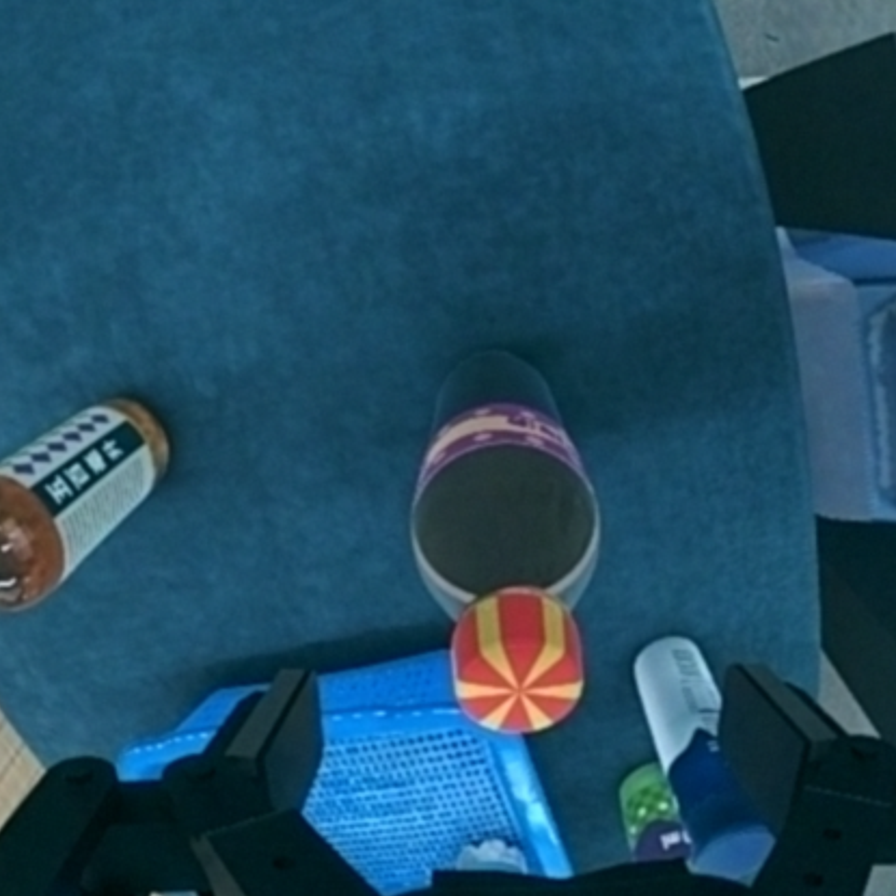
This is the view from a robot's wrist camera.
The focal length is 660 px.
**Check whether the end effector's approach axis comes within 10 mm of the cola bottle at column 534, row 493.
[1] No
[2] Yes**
1

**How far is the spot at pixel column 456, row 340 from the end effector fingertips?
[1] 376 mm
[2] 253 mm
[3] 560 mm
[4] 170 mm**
2

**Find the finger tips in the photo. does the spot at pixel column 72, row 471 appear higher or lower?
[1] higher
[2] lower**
1

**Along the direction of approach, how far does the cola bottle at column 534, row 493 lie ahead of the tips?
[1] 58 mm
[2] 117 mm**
1

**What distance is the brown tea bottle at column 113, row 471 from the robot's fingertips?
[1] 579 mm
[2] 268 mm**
2

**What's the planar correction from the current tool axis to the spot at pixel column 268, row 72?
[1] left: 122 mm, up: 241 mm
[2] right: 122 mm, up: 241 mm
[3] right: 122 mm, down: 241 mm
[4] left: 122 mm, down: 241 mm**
1

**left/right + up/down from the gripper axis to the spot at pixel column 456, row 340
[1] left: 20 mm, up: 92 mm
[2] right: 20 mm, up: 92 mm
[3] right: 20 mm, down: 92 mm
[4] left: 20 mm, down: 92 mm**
1

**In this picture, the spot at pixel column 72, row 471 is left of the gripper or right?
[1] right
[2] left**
2

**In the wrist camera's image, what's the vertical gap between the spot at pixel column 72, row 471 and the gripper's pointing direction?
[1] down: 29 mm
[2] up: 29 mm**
2

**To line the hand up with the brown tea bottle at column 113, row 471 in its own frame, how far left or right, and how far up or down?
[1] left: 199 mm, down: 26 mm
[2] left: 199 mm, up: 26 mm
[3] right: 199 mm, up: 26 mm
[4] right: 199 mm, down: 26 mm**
2

